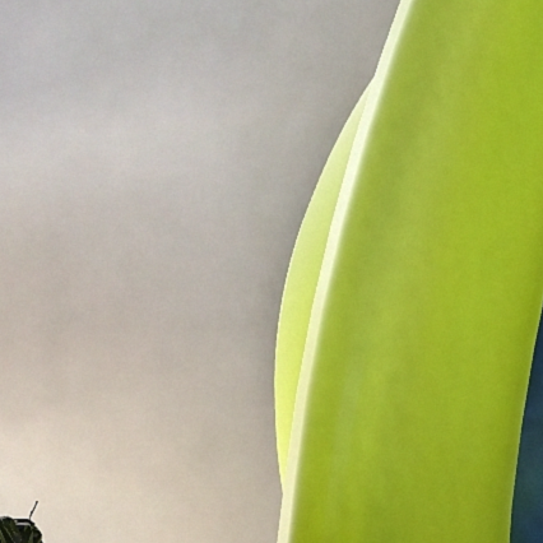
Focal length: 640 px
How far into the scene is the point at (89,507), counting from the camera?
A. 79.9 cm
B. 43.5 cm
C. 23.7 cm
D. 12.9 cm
C
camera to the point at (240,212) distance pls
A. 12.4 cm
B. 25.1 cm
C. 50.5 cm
B
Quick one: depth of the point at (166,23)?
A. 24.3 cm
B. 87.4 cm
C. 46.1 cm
A
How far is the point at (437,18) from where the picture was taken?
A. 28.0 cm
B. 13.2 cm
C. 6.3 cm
C
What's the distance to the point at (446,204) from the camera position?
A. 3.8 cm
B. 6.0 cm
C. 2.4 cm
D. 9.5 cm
B
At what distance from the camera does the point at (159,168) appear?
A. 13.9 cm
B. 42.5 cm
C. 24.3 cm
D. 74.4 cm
C
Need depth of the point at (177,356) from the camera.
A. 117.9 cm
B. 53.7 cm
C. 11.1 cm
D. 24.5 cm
D
